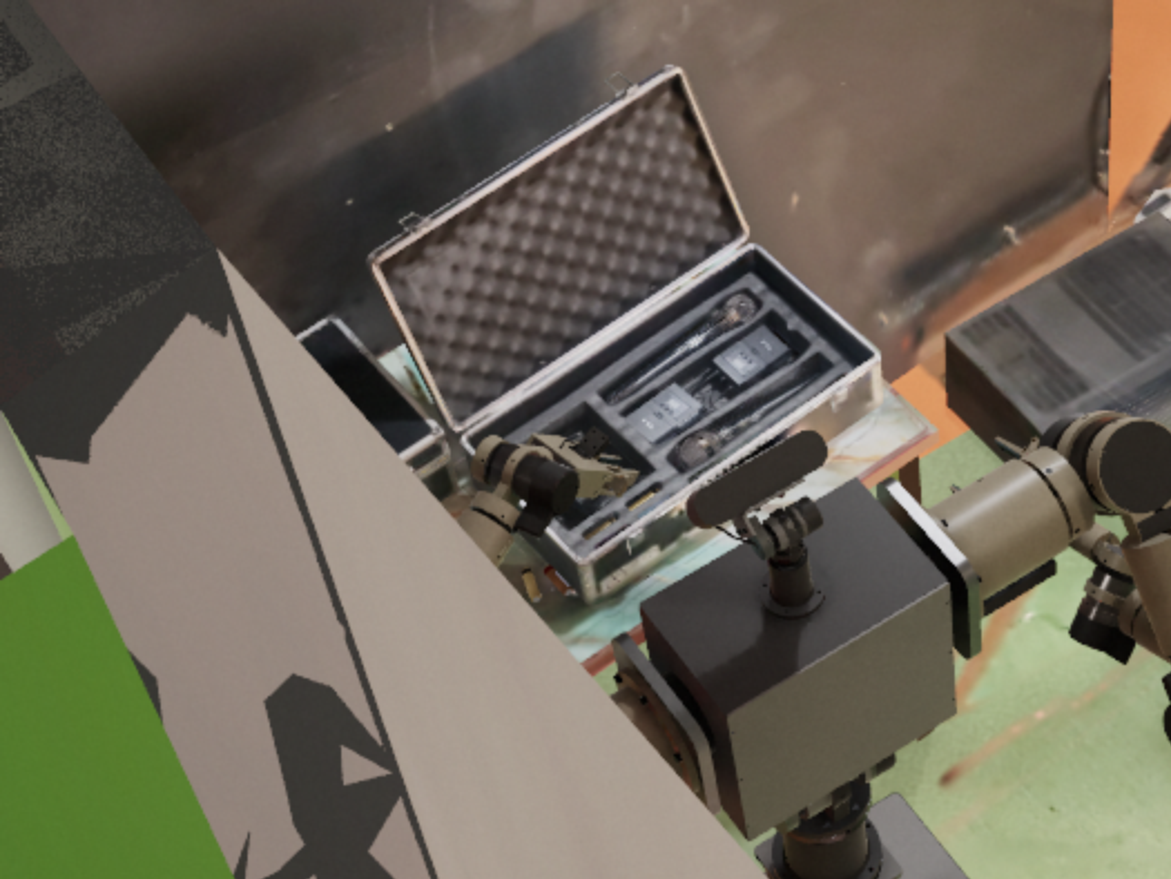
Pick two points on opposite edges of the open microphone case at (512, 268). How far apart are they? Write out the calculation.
Real size ≈ 50.8 cm
Edges: (404, 341), (711, 136)
Size in the image = √((711 − 404)² + (341 − 136)²) = 369 px
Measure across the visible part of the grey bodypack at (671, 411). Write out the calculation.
Real size ≈ 8.5 cm
Edges: (642, 432), (691, 397)
Size in the image = √((691 − 642)² + (432 − 397)²) = 60 px
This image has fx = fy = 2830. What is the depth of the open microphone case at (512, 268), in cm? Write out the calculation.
Distance = focal length × real size ÷ size in the image = 2830 × 50.8 ÷ 369 = 389.6 cm
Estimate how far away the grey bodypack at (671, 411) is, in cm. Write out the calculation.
Distance = focal length × real size ÷ size in the image = 2830 × 8.5 ÷ 60 = 400.9 cm
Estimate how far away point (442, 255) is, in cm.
363.2
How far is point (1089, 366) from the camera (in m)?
4.567
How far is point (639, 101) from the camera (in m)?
3.724
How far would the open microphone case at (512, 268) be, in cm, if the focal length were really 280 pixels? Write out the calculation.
Distance = focal length × real size ÷ size in the image = 280 × 50.8 ÷ 369 = 38.5 cm
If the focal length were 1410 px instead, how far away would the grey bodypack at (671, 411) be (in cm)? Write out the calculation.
Distance = focal length × real size ÷ size in the image = 1410 × 8.5 ÷ 60 = 199.8 cm
